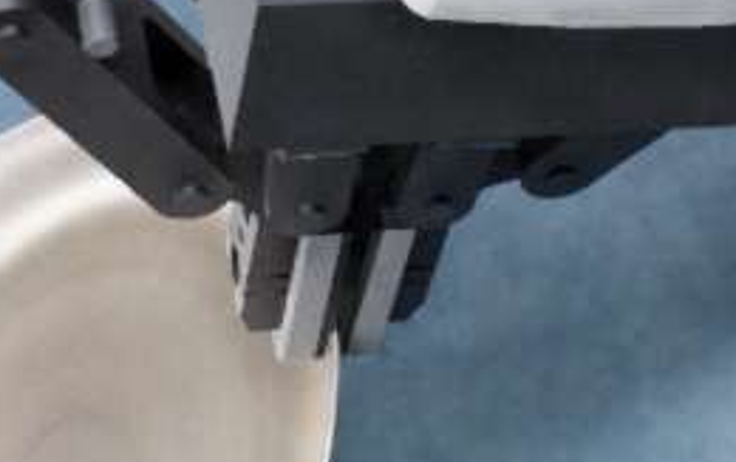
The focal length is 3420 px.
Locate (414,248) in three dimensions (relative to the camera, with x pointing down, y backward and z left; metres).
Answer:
(0.003, -0.520, -0.007)

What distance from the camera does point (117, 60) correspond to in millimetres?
467

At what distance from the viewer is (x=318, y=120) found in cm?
36.8

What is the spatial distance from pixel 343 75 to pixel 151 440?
0.212m

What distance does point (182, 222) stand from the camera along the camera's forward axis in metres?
0.580

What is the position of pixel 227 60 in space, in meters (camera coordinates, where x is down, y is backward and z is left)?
(-0.018, -0.367, 0.015)

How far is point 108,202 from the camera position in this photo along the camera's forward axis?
593 millimetres

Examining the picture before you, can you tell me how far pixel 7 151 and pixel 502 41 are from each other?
253 millimetres

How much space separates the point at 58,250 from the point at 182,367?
4.4 cm

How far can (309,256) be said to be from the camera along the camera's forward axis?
1.673 ft

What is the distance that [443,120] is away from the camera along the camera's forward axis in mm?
372

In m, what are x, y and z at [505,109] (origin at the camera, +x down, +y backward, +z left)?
(-0.013, -0.372, -0.015)

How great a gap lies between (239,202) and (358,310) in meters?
0.033

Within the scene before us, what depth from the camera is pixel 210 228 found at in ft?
1.886

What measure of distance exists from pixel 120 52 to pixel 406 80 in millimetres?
111

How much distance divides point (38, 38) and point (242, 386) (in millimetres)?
117

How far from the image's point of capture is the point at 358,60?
0.360 metres

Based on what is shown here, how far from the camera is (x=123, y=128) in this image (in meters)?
0.474
